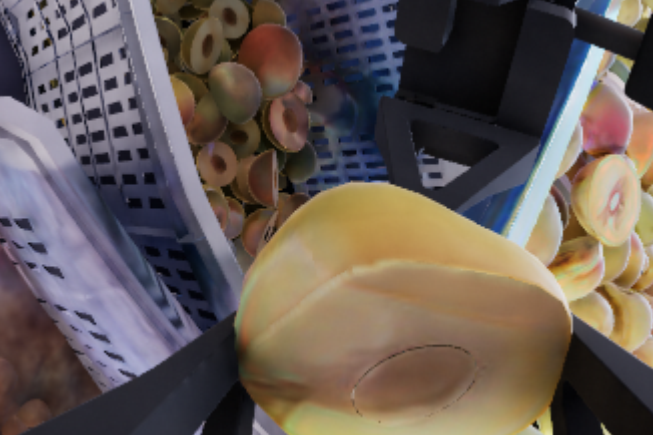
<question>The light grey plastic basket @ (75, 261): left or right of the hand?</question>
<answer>left</answer>
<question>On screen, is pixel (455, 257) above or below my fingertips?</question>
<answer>above</answer>
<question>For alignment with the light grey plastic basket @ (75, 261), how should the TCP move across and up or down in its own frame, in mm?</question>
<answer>180 millimetres to the left; 87 millimetres down</answer>
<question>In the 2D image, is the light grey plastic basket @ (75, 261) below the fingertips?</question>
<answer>no</answer>
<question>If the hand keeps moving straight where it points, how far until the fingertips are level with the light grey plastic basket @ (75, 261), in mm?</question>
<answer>148 millimetres</answer>
